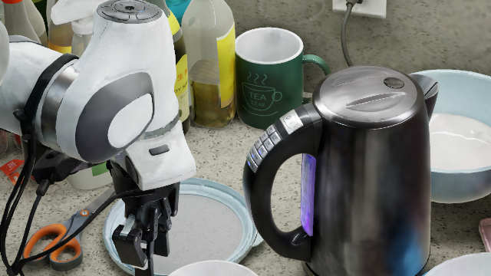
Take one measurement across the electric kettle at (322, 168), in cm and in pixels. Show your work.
True size ≈ 20.8 cm
Edge pixels: (244, 164), (431, 175)
Apparent size = √((431 − 244)² + (175 − 164)²) = 187 px
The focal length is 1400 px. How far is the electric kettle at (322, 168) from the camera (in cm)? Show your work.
Distance = focal length × true size ÷ apparent size = 1400 × 20.8 ÷ 187 = 155.7 cm
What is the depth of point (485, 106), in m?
1.808
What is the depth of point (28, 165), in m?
1.413
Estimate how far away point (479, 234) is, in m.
1.696
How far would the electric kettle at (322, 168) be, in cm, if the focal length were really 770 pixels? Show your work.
Distance = focal length × true size ÷ apparent size = 770 × 20.8 ÷ 187 = 85.6 cm
